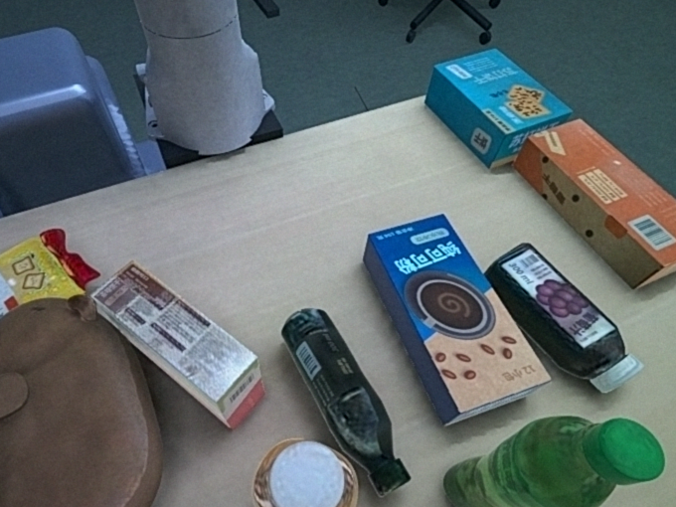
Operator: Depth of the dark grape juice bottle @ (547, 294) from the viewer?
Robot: Approximately 16.1 in.
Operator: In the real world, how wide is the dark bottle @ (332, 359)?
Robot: Around 1.9 in across.
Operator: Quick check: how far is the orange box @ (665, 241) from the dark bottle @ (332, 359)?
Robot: About 15.5 in.
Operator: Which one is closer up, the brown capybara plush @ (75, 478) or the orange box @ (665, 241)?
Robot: The brown capybara plush, by the look of it.
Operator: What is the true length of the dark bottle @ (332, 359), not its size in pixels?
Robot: I'd guess 6.1 in.
